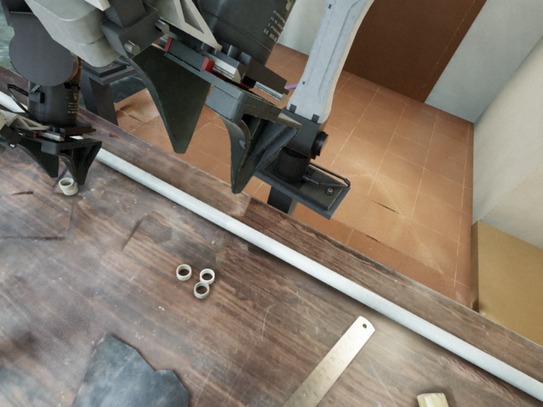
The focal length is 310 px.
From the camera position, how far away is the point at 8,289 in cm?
40.3

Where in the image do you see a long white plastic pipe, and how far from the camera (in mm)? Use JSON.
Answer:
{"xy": [211, 213], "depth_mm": 518}

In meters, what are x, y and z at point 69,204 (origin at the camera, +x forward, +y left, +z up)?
(0.502, 0.325, -0.002)

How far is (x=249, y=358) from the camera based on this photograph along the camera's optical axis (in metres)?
0.40

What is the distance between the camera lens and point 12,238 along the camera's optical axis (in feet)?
1.47

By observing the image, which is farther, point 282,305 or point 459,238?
point 459,238

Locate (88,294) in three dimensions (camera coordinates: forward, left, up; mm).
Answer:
(417, 244, -122)

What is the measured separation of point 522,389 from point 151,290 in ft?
1.75

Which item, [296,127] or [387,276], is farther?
[387,276]

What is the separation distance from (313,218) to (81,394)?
4.240 feet

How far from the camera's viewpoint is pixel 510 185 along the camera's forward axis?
1564 mm

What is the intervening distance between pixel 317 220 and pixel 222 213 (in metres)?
1.09

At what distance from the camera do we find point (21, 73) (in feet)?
1.09

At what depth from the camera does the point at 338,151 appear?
1970mm

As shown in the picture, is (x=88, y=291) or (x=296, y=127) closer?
(x=296, y=127)

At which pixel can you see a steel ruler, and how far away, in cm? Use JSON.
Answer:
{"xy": [303, 398], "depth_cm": 38.2}

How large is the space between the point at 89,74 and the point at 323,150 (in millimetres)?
1433

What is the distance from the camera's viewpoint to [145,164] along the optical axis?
591 mm

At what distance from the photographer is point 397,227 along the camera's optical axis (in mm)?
1632
